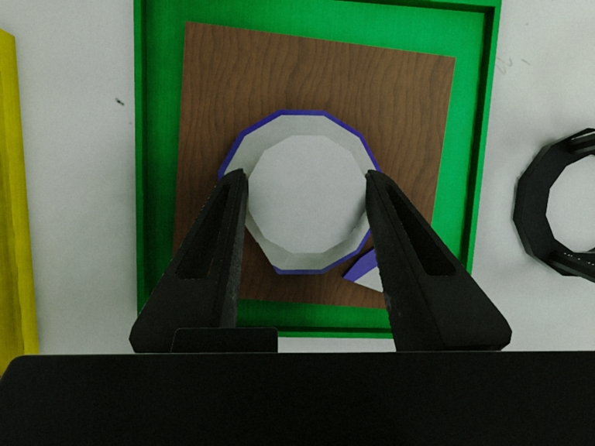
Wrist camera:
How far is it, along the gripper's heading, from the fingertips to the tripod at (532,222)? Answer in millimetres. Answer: 32 millimetres
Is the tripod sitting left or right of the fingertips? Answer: Right
